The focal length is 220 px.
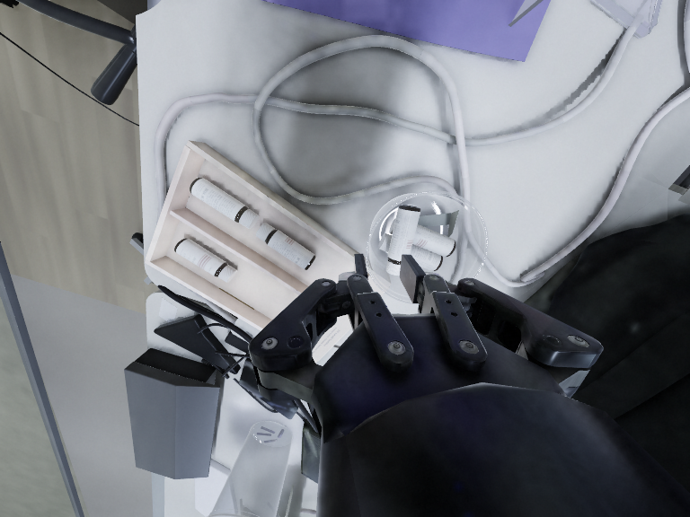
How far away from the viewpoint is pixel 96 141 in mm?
955

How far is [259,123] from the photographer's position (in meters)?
0.233

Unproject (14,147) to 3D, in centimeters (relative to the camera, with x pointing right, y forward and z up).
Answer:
(-152.1, 99.2, 51.1)

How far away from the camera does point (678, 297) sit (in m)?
0.192

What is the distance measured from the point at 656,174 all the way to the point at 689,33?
0.392 feet

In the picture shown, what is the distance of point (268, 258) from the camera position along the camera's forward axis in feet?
0.993

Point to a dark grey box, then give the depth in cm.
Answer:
[182,427], 38.6 cm

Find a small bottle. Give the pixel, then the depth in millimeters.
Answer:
(401, 245), 233 millimeters

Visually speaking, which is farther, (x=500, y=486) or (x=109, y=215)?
(x=109, y=215)

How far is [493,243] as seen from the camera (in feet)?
0.894

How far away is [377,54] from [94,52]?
131.7 cm

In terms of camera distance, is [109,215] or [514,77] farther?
[109,215]

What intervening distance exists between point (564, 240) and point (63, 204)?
1.885 metres

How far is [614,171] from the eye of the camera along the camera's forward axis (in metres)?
0.234

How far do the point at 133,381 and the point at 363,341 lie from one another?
0.464 meters

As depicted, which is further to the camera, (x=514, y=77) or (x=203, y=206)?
(x=203, y=206)

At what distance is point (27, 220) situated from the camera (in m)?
1.130

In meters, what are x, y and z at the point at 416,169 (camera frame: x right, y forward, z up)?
(0.082, 0.247, 0.103)

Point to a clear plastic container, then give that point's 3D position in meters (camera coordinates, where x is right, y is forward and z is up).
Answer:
(255,480), at (-0.146, 0.353, -0.364)

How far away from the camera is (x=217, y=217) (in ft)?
0.936

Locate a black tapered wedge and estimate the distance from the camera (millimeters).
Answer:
(185,331), 347 millimeters
